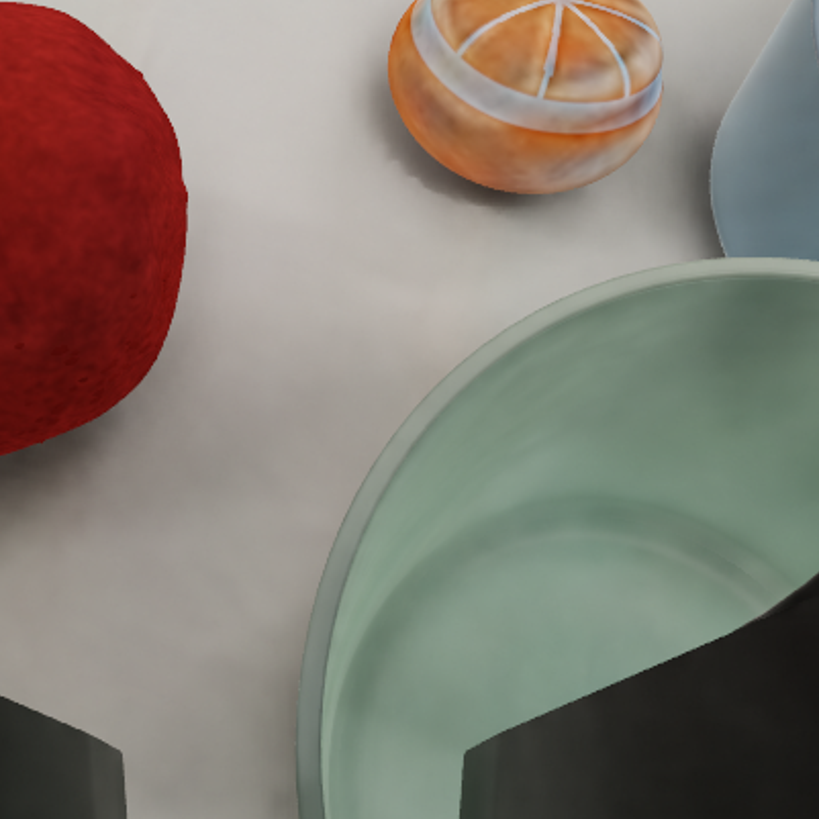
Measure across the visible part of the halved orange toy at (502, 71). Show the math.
Real size ~ 5.6 cm
Endpoints: (388, 71), (661, 71)
Apparent size = 661 - 388 = 273 px
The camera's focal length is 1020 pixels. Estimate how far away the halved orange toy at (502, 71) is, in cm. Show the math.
Depth = focal length * real size / apparent size = 1020 * 5.6 / 273 = 20.9 cm
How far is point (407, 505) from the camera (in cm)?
14.8
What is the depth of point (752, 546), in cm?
19.7
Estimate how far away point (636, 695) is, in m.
0.055
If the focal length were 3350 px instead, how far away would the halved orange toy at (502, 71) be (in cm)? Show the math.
Depth = focal length * real size / apparent size = 3350 * 5.6 / 273 = 68.7 cm
